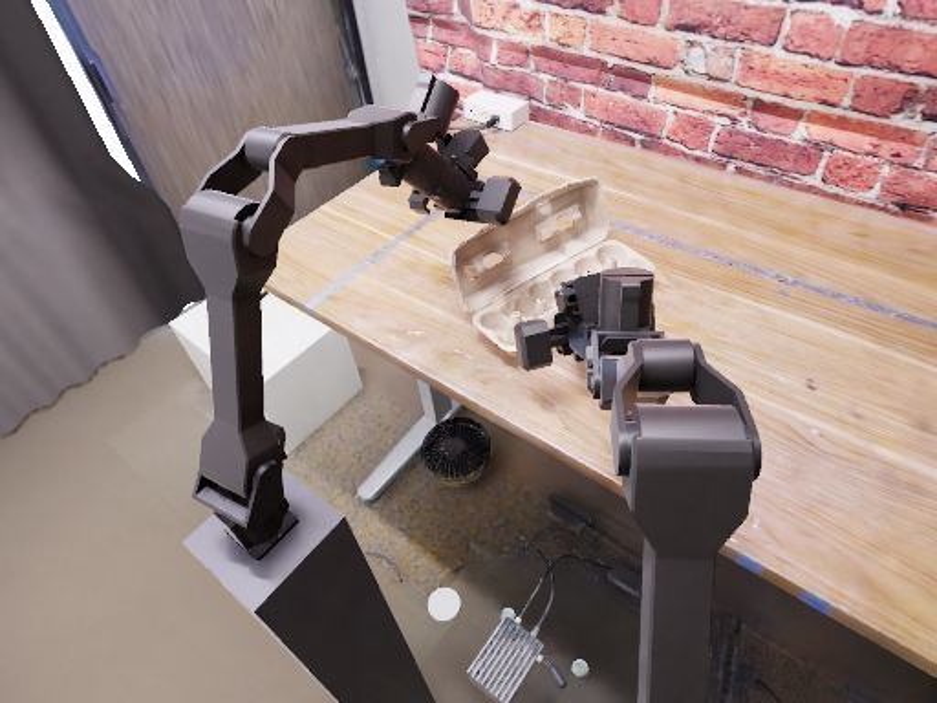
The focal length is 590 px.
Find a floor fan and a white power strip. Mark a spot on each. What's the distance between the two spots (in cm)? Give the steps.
Floor fan: pixel (449, 456), depth ~ 170.0 cm
White power strip: pixel (478, 108), depth ~ 137.2 cm
Gap across the image ~ 86.4 cm
Depth gap = 170.0 - 137.2 = 32.8 cm
Total distance = sqrt(gap across the image**2 + depth gap**2) = sqrt(86.4**2 + 32.8**2) = 92.4 cm
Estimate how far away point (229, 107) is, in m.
2.236
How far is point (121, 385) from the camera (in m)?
2.129
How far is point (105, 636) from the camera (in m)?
1.516
